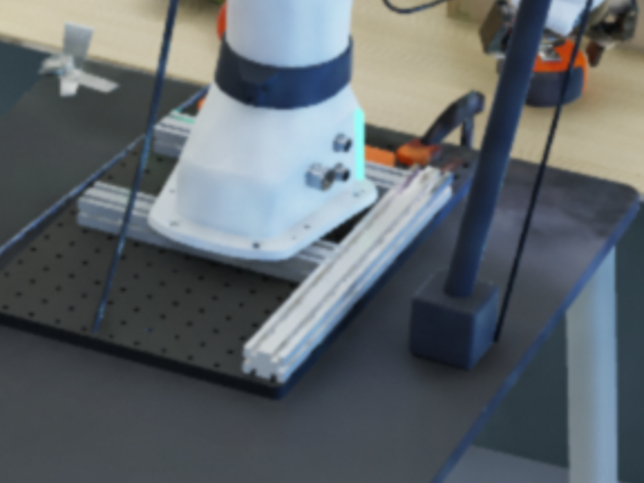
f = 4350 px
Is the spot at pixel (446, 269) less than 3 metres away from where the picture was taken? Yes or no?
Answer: no
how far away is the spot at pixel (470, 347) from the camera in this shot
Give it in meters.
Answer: 3.7
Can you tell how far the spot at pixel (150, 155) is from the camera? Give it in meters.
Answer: 4.0
